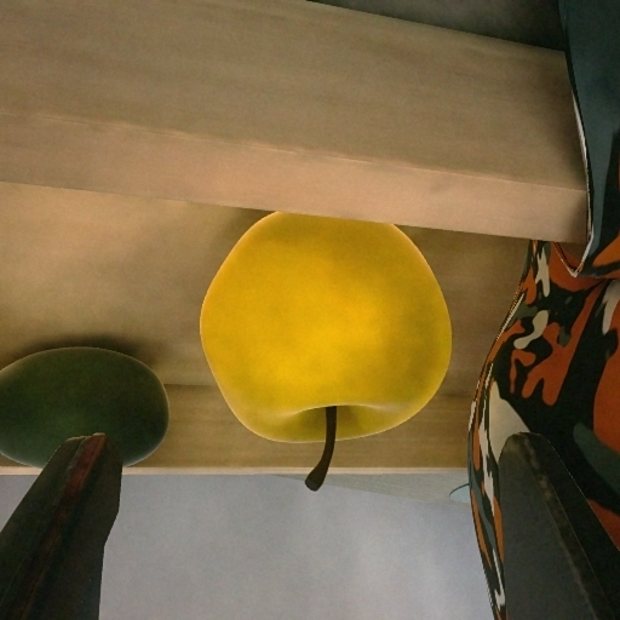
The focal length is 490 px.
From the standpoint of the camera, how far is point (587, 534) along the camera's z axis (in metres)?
0.08

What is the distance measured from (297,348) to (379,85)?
0.06 m

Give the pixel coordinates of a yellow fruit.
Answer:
(340, 361)

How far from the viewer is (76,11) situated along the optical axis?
93 mm

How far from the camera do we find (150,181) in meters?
0.09

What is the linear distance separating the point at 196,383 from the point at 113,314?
84mm

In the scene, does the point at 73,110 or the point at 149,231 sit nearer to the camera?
the point at 73,110

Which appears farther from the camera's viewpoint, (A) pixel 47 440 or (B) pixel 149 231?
(A) pixel 47 440

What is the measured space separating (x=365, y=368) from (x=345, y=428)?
0.137ft

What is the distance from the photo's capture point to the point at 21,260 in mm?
183

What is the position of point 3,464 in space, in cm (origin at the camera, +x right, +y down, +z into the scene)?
(-15.6, 7.8, 24.6)

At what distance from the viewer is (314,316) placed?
0.391 ft

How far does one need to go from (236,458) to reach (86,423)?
93 millimetres

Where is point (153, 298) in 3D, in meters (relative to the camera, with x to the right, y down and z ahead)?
(-0.068, -0.005, 0.209)

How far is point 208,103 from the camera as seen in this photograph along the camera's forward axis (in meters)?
0.09

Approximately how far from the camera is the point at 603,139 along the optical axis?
9.6cm

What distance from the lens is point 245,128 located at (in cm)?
8.5

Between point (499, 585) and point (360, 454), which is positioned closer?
point (499, 585)
